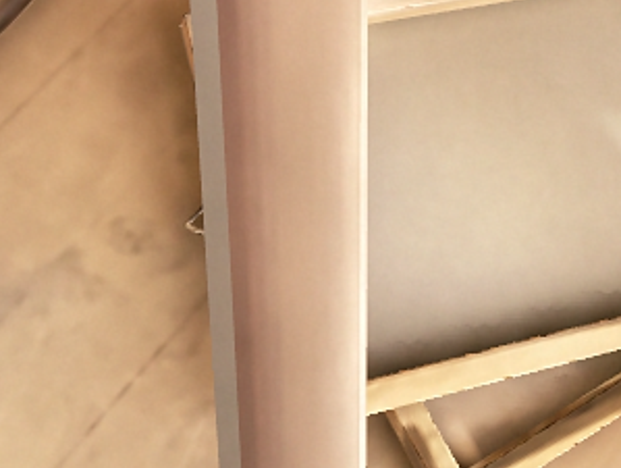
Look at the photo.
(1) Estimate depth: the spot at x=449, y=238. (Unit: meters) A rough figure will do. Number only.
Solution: 0.40
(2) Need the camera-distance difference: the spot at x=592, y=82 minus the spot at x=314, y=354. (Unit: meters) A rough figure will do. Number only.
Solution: 0.34
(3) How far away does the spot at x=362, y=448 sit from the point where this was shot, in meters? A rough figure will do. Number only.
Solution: 0.09
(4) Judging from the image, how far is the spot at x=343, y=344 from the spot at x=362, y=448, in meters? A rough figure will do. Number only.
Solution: 0.01
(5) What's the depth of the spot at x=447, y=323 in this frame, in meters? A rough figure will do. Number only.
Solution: 0.39
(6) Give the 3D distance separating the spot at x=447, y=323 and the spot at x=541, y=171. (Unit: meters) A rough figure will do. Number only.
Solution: 0.08
